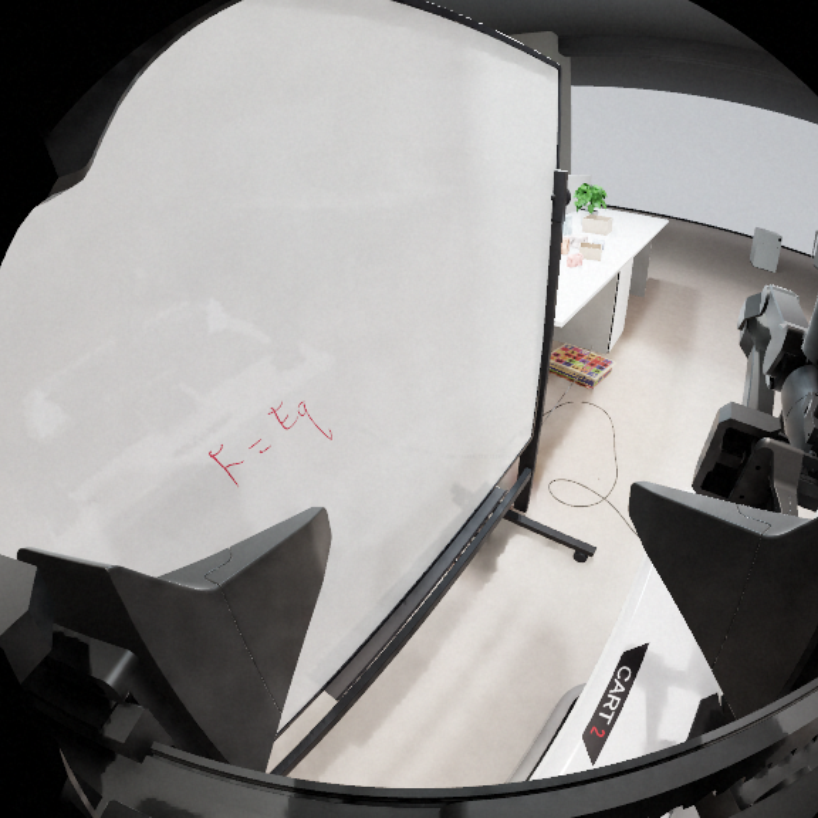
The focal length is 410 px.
For the tool to point directly at the point at (428,262), does it move up or down in the camera picture? up
how far the point at (709,480) from gripper fingers 195 millimeters
The point at (428,262) — left of the gripper or not? (Y/N) Y
How far is the point at (232,306) laterally from where the fingertips are? left by 167 millimeters
Give the vertical distance between the gripper's pointing direction and the point at (232,306) in the hand-mounted camera view. up by 66 millimeters
